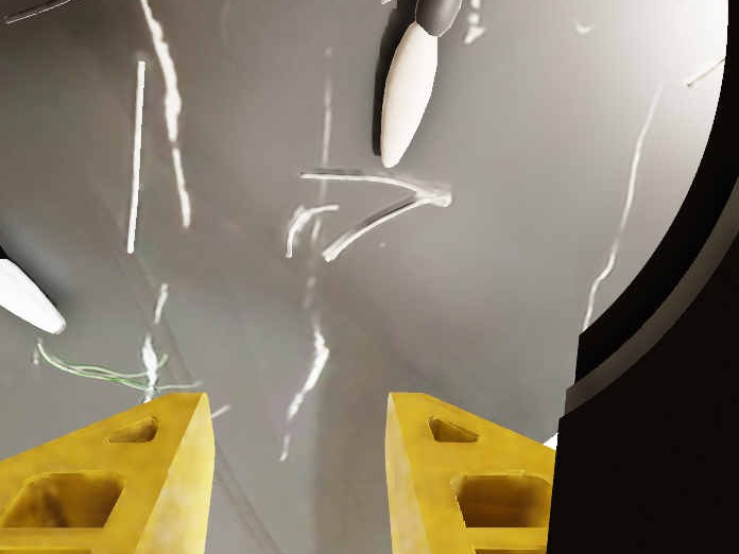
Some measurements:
### Can you see if the slim beige stick seen at (401,118) is left of the fingertips?
no

### I want to know the distance between the gripper fingertips and the point at (114,267). Tell me briefly.
About 13.3 cm from the point at (114,267).

### Gripper pointing at the point at (18,284) with under 4.5 cm of offset from its axis?
no

### If the hand keeps moving straight where it points, how far until the fingertips are level with the slim beige stick seen at (401,118)? Tell me briefly.
It's 9.7 cm.

### Do you need to move left to be aligned with the point at (233,467)?
yes

